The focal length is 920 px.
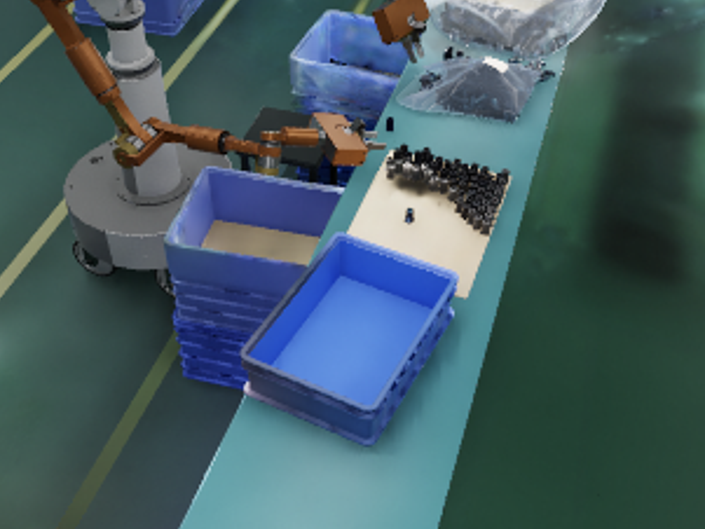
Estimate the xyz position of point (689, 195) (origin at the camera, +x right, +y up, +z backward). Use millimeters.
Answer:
(812, 165, -2252)

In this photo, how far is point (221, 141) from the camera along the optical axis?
2156 millimetres

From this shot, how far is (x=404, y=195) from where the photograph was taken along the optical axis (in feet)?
7.296

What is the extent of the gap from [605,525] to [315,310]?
719mm

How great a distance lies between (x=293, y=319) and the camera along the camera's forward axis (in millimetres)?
1850

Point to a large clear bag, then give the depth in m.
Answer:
(495,22), 2.673 m

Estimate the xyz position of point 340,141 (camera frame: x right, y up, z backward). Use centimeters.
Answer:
(-2.8, 28.3, -214.9)

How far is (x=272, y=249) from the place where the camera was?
2.687m

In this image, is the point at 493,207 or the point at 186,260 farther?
the point at 186,260

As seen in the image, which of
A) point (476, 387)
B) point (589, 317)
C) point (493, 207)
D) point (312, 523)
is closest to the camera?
point (312, 523)

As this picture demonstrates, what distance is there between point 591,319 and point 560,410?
264mm

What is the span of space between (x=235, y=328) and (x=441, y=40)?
3.406 ft

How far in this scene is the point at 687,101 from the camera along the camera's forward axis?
2545 mm

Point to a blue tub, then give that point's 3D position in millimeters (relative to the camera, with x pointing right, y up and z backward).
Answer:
(368, 359), at (32, -190, -1833)

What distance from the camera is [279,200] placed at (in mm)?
2670

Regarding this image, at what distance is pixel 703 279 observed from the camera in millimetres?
2038

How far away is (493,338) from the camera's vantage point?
1.904m

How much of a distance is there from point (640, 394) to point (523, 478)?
1.056ft

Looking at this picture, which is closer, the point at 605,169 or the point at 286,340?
the point at 286,340
